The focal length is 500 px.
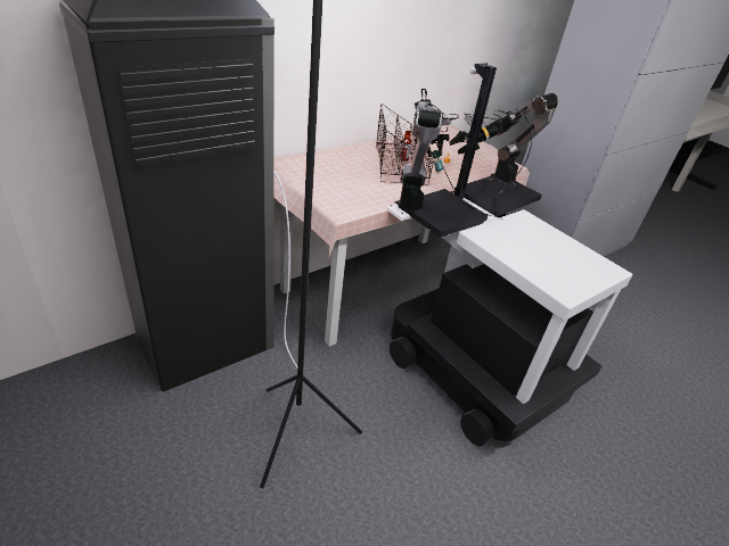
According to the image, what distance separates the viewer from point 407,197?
6.563ft

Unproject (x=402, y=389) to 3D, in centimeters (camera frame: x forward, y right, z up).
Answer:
(229.2, 17.4, -53.3)

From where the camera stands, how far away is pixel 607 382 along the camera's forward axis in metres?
2.47

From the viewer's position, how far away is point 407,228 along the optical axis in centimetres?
324.9

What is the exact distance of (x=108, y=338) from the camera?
7.589ft

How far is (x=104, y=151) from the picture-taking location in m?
1.59

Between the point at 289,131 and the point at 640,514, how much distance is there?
7.042 ft

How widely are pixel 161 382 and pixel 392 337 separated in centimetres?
106.3

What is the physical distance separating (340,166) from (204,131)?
85.3 cm

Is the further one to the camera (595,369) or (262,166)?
(595,369)

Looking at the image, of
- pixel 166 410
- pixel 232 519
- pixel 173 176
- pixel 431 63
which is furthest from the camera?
pixel 431 63

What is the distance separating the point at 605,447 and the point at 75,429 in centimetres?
217.4

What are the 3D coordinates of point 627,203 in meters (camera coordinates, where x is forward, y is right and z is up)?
(3.080, 1.611, 0.430)

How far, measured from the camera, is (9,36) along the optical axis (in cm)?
151.5

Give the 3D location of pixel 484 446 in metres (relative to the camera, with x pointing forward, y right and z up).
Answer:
(2.097, 0.502, -0.725)

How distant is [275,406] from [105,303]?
2.874ft

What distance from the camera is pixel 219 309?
207.1cm

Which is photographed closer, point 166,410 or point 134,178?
point 134,178

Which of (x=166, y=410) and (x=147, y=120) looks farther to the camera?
(x=166, y=410)

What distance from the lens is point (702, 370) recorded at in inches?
102.85

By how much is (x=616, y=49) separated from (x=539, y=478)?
198.5 cm

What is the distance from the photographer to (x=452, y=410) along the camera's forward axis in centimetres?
223.0

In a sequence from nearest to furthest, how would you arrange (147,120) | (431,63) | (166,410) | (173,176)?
(147,120) → (173,176) → (166,410) → (431,63)
